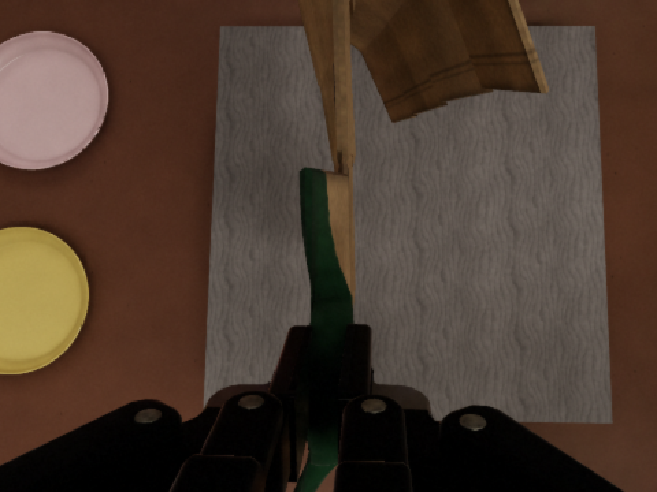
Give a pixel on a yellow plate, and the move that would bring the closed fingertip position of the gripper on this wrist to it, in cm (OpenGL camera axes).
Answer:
[41,284], offset (-37.1, -2.0, -66.4)

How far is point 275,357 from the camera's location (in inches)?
27.47

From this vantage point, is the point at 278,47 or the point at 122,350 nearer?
the point at 278,47

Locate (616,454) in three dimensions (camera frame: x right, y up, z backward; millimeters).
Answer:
(352, -255, -762)

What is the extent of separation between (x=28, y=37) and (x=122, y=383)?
1.574 feet

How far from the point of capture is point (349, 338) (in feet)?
0.50

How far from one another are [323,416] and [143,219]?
0.73m

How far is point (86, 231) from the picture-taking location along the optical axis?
843 millimetres

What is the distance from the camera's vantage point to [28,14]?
89.2cm

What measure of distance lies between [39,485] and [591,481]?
8.7 cm

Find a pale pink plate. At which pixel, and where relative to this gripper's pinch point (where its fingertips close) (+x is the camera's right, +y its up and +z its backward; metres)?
(49, 86), offset (-0.377, 0.246, -0.702)

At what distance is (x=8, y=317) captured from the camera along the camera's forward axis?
2.719 feet

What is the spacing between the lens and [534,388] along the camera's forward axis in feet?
2.22

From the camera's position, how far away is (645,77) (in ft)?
2.71

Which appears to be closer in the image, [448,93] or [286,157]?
[448,93]

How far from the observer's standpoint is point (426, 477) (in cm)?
11.3

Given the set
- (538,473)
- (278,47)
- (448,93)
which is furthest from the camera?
(278,47)

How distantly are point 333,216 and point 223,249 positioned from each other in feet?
1.75

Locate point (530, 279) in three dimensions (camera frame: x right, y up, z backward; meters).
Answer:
(0.223, -0.037, -0.692)
